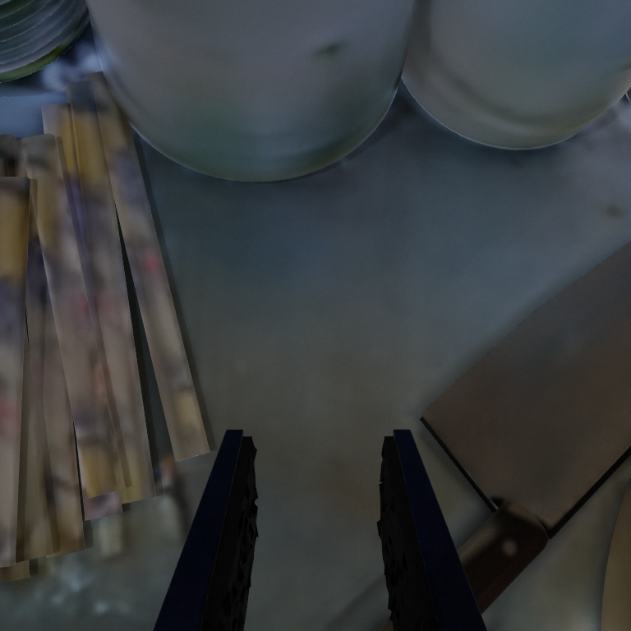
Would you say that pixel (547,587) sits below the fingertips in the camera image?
Yes.

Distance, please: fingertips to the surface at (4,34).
The surface at (4,34) is 29.7 cm away.

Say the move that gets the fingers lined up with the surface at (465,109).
Move the gripper 8.7 cm right and 7.5 cm up.

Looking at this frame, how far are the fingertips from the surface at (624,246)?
31.9 cm, roughly.

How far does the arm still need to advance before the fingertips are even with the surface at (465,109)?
About 26.2 cm along the axis.

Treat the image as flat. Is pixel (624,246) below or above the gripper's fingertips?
Pixel (624,246) appears above the gripper's fingertips in the image.

